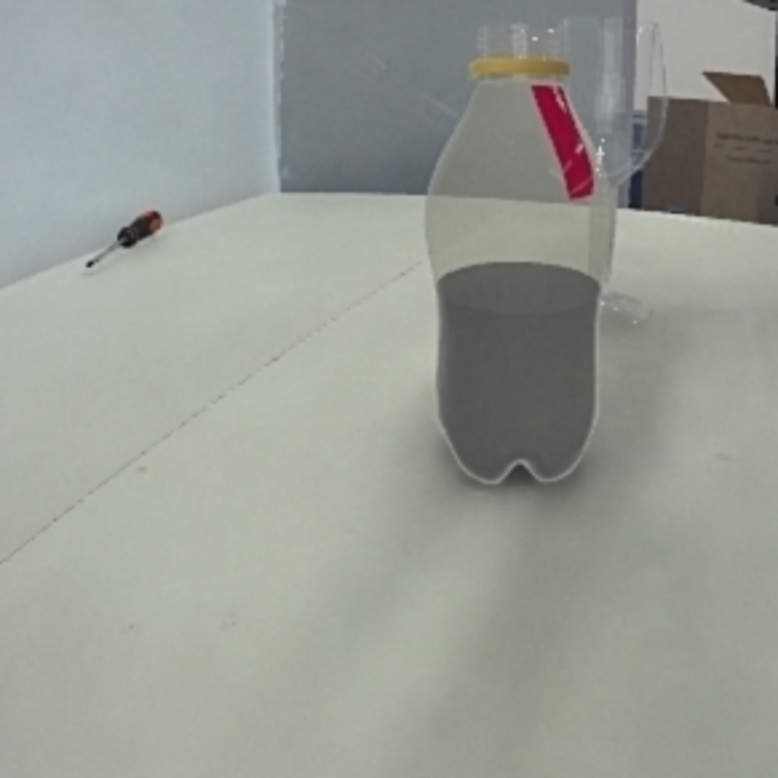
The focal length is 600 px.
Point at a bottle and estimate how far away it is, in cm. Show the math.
Pixel: (498, 257)
Edges: (427, 252), (612, 252)
Size in pixels = 612 - 427 = 185 px
Real size ≈ 5.6 cm
Depth = focal length × real size / size in pixels = 600 × 5.6 / 185 = 18.2 cm
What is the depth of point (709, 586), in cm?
15.9
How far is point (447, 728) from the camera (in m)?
0.120
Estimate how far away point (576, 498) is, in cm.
20.1
